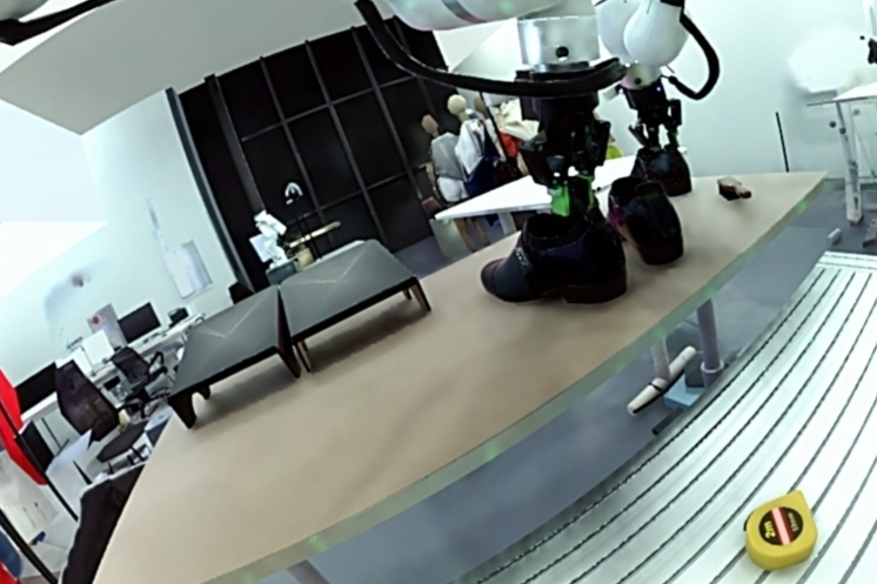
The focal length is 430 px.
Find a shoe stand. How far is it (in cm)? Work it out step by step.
Position in the image: (322, 283)
Endpoints: (289, 329), (408, 270)
Size in pixels = √((408 - 289)² + (329 - 270)²) = 133 px
Real size ≈ 21.2 cm
Distance = focal length · real size / size in pixels = 430 · 21.2 / 133 = 68.5 cm
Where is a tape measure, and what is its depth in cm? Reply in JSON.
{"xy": [769, 542], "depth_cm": 22.1}
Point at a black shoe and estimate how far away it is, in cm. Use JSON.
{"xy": [597, 273], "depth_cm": 45.3}
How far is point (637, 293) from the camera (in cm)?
46.1
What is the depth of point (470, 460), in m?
0.32
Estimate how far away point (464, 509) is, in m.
1.38
